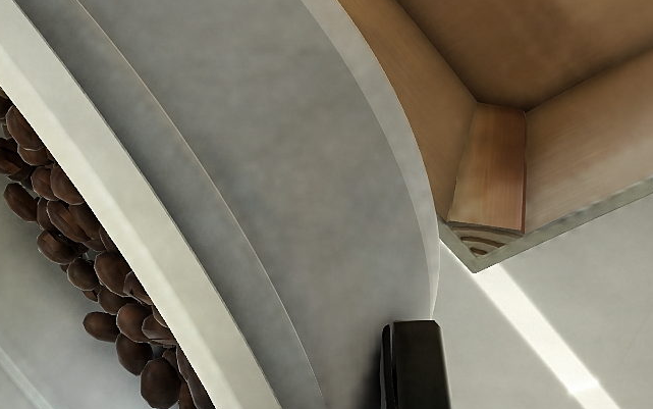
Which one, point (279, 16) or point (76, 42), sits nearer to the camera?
point (76, 42)

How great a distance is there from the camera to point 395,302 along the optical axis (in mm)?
112

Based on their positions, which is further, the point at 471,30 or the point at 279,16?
the point at 471,30

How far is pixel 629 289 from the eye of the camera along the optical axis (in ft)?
0.940

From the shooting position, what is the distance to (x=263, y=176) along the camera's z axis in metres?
0.092

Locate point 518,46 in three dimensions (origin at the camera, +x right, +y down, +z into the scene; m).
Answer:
(0.052, -0.043, 0.237)

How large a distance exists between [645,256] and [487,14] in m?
0.099

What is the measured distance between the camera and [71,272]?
186 mm

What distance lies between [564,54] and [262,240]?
0.168 meters

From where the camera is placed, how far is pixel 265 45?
101mm

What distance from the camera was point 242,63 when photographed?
0.317ft

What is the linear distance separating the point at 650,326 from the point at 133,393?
0.604ft

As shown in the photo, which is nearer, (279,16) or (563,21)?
(279,16)

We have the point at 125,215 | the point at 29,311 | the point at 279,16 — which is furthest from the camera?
the point at 29,311

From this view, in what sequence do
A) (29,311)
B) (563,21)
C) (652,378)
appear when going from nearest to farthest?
1. (29,311)
2. (563,21)
3. (652,378)

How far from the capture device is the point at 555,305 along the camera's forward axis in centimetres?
29.9

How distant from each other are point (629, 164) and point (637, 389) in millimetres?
149

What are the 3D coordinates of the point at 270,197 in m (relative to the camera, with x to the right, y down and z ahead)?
(-0.006, -0.001, 0.092)

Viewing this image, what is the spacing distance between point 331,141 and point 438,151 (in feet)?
0.392

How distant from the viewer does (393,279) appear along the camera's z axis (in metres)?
0.111

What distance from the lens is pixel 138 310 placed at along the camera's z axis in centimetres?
17.0

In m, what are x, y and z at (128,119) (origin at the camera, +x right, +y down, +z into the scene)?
(-0.018, -0.008, 0.080)

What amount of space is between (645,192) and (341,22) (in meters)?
0.101
